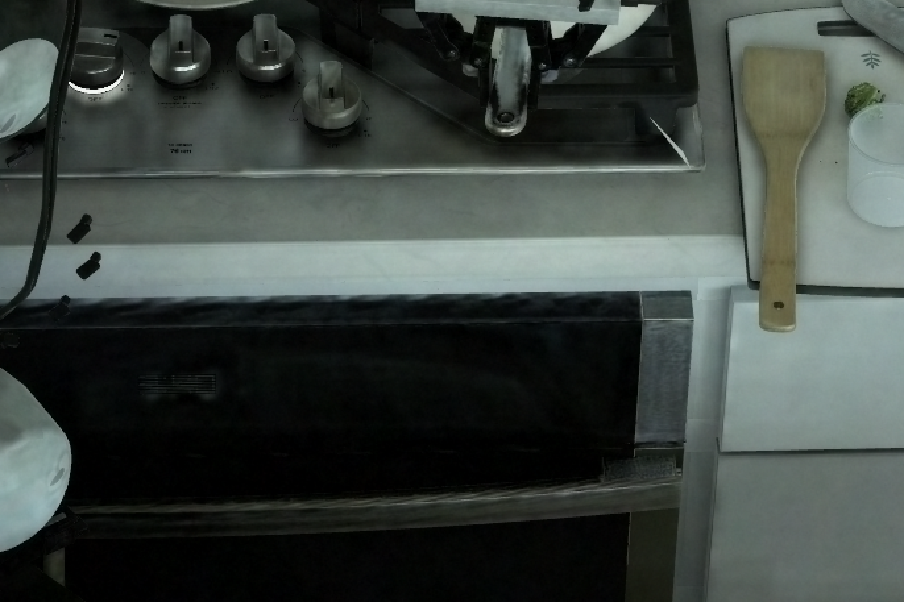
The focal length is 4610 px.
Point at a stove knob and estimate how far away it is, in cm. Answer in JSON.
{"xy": [181, 55], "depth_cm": 334.2}
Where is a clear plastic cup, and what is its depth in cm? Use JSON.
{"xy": [886, 174], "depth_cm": 326.5}
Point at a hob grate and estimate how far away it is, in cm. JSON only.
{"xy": [681, 62], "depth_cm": 336.9}
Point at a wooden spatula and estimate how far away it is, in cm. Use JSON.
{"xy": [780, 82], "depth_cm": 340.5}
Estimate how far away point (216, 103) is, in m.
3.360
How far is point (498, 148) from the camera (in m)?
3.348
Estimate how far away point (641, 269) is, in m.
3.317
